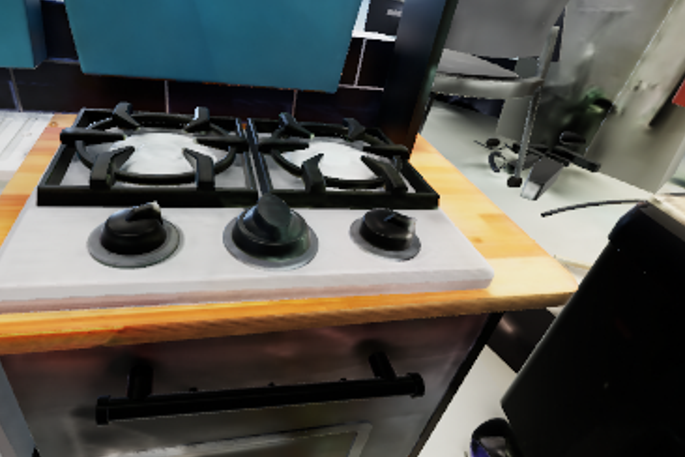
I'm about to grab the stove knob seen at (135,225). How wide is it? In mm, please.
About 34 mm.

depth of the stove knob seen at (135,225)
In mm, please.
It's about 225 mm away.

